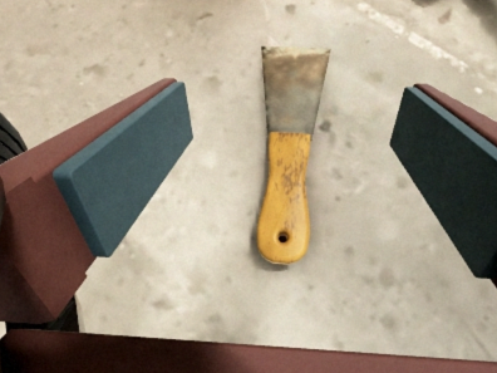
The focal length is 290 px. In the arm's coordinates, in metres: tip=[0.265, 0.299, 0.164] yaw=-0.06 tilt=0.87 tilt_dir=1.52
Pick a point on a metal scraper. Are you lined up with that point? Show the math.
Metal scraper: at (288, 107)
Where the gripper would land if it went straight down: (285, 189)
Error right in the image ≈ -0.001 m
Error up in the image ≈ 0.073 m
Image right, in the arm's axes = (cos(yaw), sin(yaw)) = (cos(-0.06), sin(-0.06)) = (0.998, -0.060)
Image up, in the arm's axes = (-sin(yaw), cos(yaw)) = (0.060, 0.998)
Move = error right * image right + error up * image up = -0.001 * (0.998, -0.060) + 0.073 * (0.060, 0.998) = (0.003, 0.073) m
New position = tip + move = (0.265, 0.299) + (0.003, 0.073) = (0.268, 0.372) m
Distance to move = sqrt(0.003^2 + 0.073^2) = 0.073 m
Lined up (within 0.02 m)? 0.073 >= 0.02, so no
